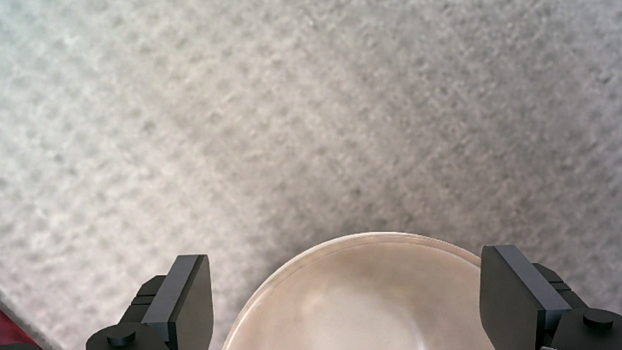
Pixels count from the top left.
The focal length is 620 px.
<question>Give the depth of the point at 122,227 relative to the camera.</question>
<answer>255 mm</answer>
<question>depth from camera for the point at 377,317</question>
<answer>259 mm</answer>
<question>Which is nearer to us in this shot, the point at 164,302 or the point at 35,100?</question>
<answer>The point at 164,302</answer>
